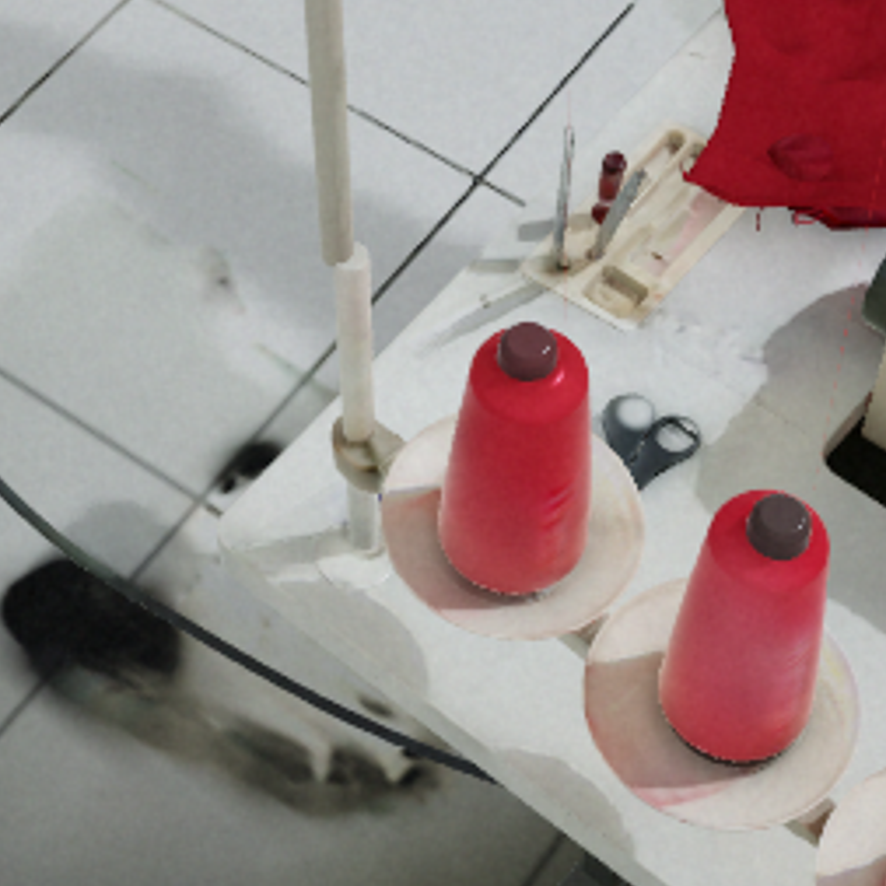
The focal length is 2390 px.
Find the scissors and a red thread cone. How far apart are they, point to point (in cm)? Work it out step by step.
Scissors: at (642, 425), depth ≈ 129.1 cm
Red thread cone: at (716, 684), depth ≈ 100.2 cm
Difference across the image ≈ 9.4 cm
Depth difference = 129.1 - 100.2 = 28.9 cm
Straight-line distance = √(difference across the image² + depth difference²) = √(9.4² + 28.9²) = 30.4 cm
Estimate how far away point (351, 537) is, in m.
1.254
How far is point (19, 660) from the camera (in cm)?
208.7
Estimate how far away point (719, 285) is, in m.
1.349
